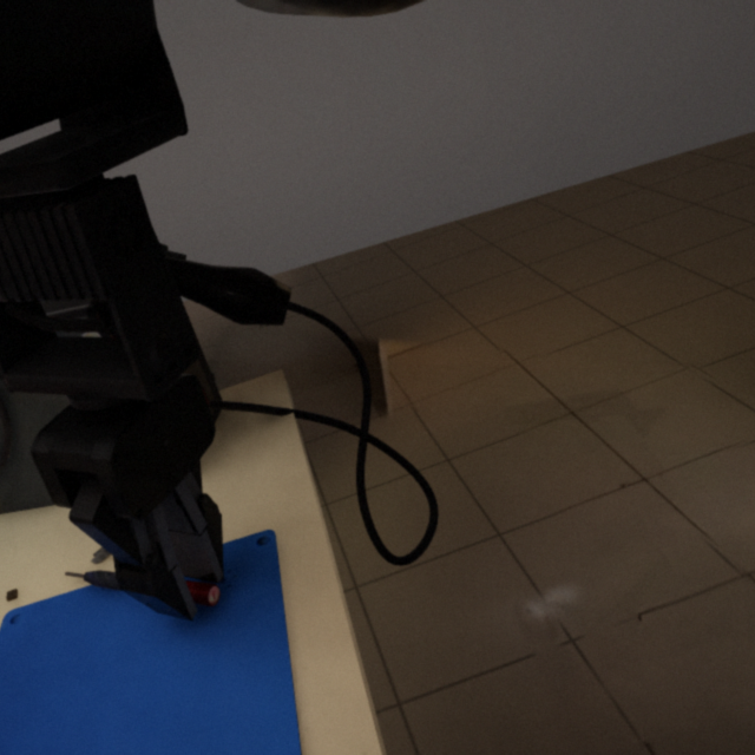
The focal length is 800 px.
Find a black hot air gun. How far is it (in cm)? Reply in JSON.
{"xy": [236, 296], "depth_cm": 65.4}
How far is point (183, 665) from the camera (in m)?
0.44
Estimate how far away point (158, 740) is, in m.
0.40
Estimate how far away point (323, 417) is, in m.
0.66
